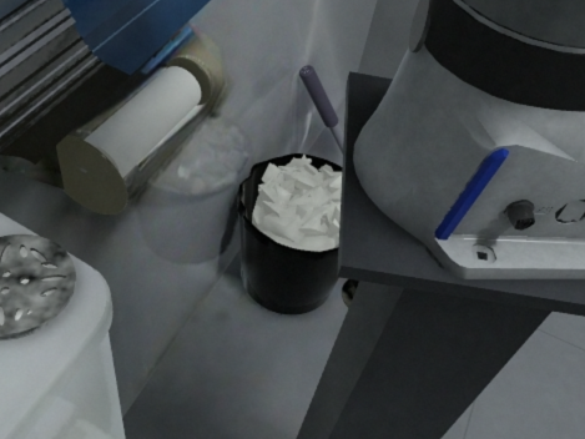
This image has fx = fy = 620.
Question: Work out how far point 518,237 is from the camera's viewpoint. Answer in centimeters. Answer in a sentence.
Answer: The camera is separated from point 518,237 by 39.3 cm.

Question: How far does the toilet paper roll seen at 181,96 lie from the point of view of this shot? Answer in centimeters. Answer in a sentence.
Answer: The camera's distance to the toilet paper roll seen at 181,96 comes out to 67.6 cm.

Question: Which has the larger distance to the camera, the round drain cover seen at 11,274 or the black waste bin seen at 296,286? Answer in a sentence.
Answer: Of the round drain cover seen at 11,274 and the black waste bin seen at 296,286, the one farther from the camera is the black waste bin.

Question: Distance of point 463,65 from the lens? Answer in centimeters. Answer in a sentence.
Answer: The distance from the camera to point 463,65 is 32.7 cm.

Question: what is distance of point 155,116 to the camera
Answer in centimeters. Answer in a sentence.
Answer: Point 155,116 has a depth from the camera of 64.2 cm.

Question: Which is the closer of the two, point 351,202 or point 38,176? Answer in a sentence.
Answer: Between point 351,202 and point 38,176, the lens is nearest to point 351,202.

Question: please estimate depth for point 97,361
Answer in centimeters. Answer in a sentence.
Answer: In this image, the depth of point 97,361 is roughly 44.8 cm.

